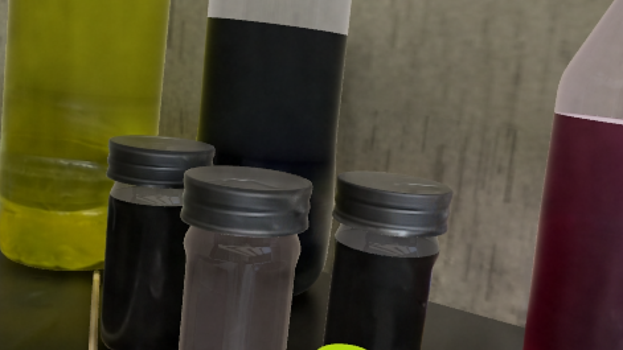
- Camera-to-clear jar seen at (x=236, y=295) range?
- Around 234 millimeters
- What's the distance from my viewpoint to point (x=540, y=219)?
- Around 288 millimeters
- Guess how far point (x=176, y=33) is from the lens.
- Around 507 millimeters
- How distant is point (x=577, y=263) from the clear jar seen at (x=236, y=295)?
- Around 133 millimeters
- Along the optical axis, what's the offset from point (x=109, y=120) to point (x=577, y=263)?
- Around -126 millimeters
